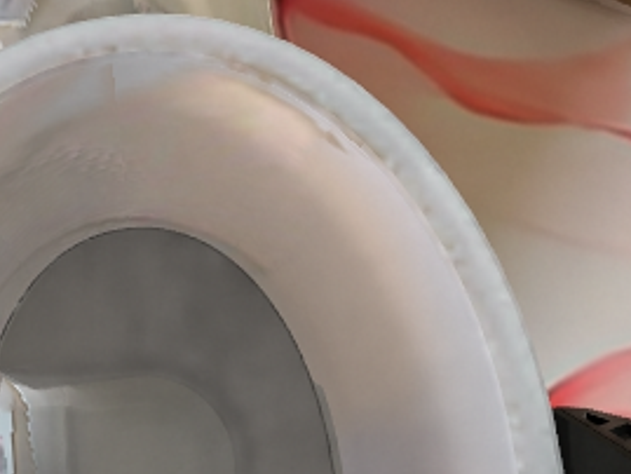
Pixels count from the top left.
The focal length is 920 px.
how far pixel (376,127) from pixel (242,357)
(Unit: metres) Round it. 0.09
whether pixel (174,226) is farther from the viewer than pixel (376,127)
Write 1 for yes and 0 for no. 1
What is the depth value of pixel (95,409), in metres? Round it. 0.25
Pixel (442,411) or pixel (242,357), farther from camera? pixel (242,357)
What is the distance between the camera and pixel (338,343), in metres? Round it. 0.18
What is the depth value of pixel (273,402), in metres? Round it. 0.19
